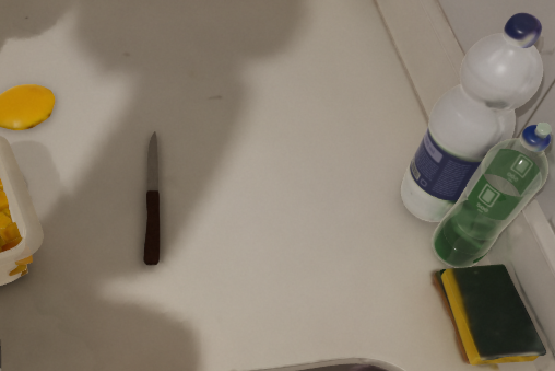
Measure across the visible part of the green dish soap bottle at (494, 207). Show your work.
Actual span ≈ 5.9 cm
Opposite edges: (466, 184), (511, 221)
Apparent span = √((511 − 466)² + (221 − 184)²) = 58 px
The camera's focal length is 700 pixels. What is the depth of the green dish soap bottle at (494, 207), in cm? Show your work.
Depth = focal length × actual span / apparent span = 700 × 5.9 / 58 = 71.2 cm
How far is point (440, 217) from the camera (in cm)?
83.9
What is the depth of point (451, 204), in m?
0.817
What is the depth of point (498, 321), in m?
0.741
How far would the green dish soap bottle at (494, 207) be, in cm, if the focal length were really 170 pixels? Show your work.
Depth = focal length × actual span / apparent span = 170 × 5.9 / 58 = 17.3 cm
